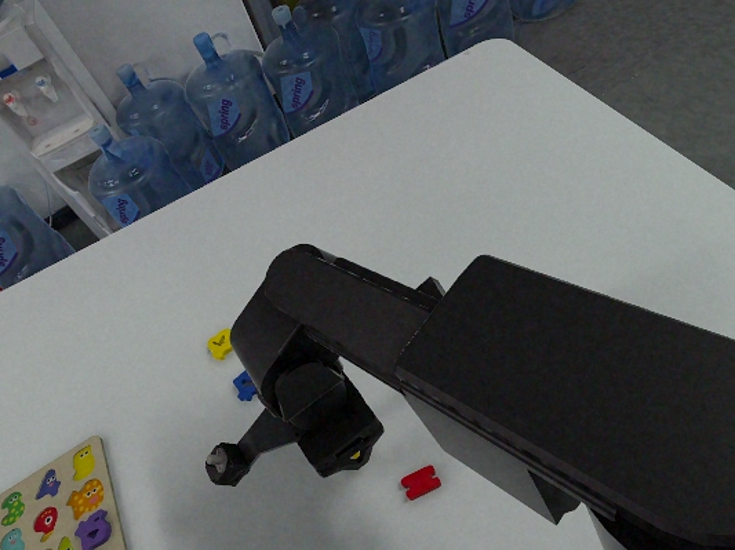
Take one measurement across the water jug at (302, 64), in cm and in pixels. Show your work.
Real size ≈ 26.9 cm
Edges: (268, 80), (340, 47)
Size in pixels = √((340 − 268)² + (80 − 47)²) = 79 px
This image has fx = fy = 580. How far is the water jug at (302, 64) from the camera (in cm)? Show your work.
Distance from the camera = focal length × real size / size in pixels = 580 × 26.9 / 79 = 197.5 cm
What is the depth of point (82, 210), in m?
2.173
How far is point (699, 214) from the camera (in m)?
0.627
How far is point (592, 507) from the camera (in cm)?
22.0
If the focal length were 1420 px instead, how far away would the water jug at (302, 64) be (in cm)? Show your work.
Distance from the camera = focal length × real size / size in pixels = 1420 × 26.9 / 79 = 483.5 cm
